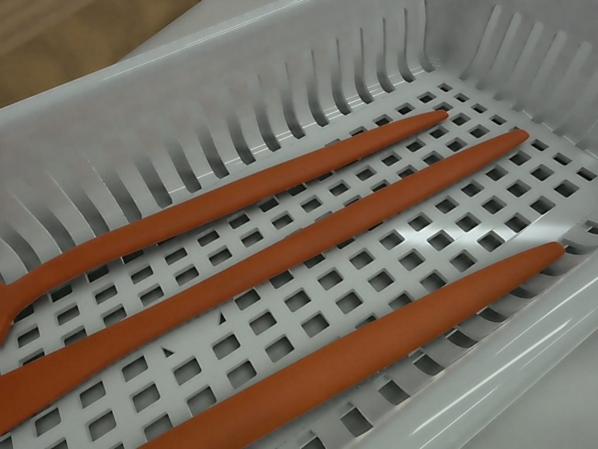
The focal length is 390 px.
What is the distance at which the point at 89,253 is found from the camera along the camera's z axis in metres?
0.10

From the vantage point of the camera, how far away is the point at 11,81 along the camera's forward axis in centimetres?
14.3

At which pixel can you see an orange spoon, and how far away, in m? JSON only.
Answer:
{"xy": [394, 332], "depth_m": 0.080}

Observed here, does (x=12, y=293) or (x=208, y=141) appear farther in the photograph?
(x=208, y=141)

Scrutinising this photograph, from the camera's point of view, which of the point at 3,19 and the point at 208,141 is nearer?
the point at 208,141

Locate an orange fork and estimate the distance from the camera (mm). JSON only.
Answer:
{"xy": [135, 231], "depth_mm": 99}

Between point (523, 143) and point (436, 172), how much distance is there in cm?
3.3

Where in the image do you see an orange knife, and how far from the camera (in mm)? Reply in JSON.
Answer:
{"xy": [72, 362], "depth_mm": 86}

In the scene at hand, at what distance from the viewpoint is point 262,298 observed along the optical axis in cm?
9.5

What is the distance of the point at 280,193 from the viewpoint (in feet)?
0.38

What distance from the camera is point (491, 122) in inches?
4.94

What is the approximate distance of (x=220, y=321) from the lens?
9.8 cm

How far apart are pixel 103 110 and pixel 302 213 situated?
2.22 inches

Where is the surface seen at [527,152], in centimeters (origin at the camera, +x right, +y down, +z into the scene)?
(6.7, -2.1, 11.6)

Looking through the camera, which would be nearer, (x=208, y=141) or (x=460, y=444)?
(x=460, y=444)

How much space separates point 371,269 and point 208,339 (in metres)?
0.04

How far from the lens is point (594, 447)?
0.08m

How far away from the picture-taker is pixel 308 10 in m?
0.11

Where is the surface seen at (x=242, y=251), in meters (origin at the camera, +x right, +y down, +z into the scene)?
(-0.015, 0.007, 0.104)

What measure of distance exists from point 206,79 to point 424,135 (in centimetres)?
6.8
